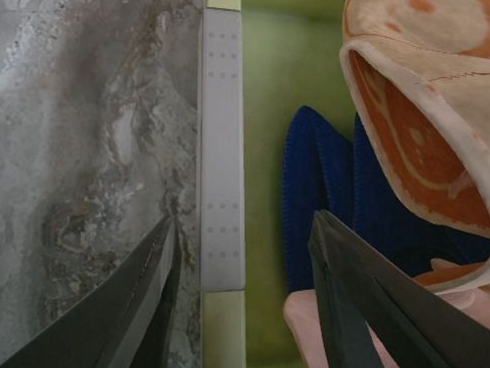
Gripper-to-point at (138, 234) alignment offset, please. Adjust 4.9 cm to the left and 4.7 cm down.
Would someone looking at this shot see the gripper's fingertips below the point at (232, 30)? Yep.
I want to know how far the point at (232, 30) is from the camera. It's roughly 9.2 cm from the lens.
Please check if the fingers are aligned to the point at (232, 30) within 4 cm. nope
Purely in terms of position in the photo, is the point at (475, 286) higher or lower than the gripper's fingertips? In the photo, the point at (475, 286) appears lower than the gripper's fingertips.
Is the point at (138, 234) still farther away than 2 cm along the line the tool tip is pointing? yep
